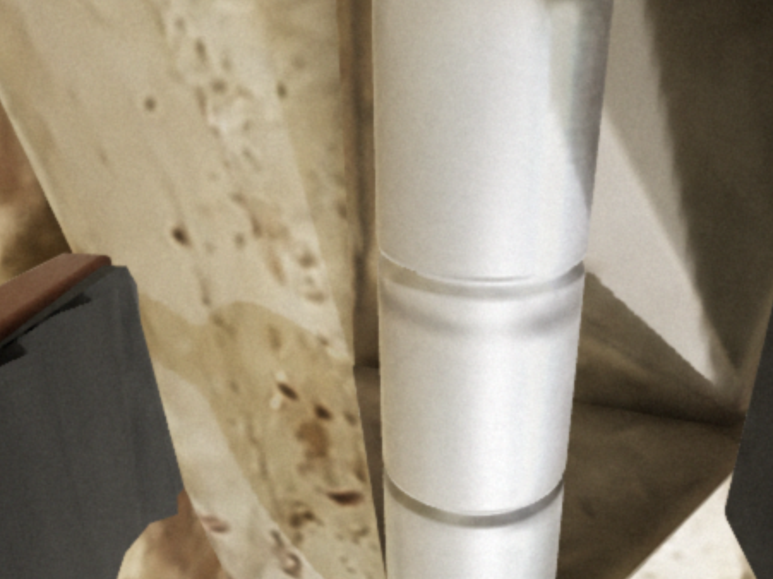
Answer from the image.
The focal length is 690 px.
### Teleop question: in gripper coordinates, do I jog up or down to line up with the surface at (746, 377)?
down

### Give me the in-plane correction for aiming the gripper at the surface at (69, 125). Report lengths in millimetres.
left by 127, up by 1

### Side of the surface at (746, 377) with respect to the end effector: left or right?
right

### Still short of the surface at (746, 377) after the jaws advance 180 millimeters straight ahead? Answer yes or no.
No.

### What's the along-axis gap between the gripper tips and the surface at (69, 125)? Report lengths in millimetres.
169

